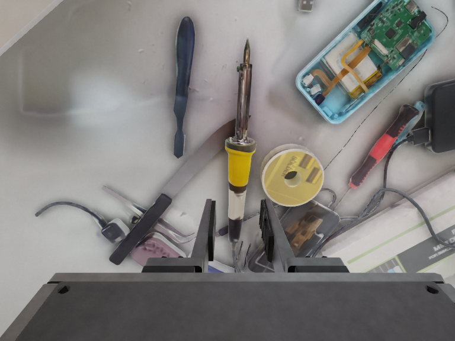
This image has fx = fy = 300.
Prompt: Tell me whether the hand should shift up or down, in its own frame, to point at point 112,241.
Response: For pointing at point 112,241, the required vertical shift in the end effector's frame is down.

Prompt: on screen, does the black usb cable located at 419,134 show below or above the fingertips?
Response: The black usb cable located at 419,134 appears above the fingertips in the 2D image.

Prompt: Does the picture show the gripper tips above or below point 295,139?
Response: The gripper tips appear below point 295,139 in the picture.

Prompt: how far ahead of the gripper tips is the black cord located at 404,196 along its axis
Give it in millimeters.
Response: Along the gripper's pointing direction, the black cord located at 404,196 lies ahead of the fingertips by 92 mm.

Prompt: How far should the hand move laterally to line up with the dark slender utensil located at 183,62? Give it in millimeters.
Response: The horizontal offset in the image from the tool tip to the dark slender utensil located at 183,62 is 48 mm left.

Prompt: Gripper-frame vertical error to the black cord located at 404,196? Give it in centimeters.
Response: In the gripper's frame, the vertical correction needed to align with the black cord located at 404,196 is 3.1 cm down.

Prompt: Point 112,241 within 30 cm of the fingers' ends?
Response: yes

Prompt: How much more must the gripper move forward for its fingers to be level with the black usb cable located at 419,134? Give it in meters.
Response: Looking down the gripper's axis, the fingertips are behind the black usb cable located at 419,134 by 0.096 m.

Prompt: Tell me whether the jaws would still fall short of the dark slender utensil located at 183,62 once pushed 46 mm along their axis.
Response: yes

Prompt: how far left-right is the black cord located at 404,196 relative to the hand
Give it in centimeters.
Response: In the left-right direction, the black cord located at 404,196 is displaced from the claw by 18.2 cm right.

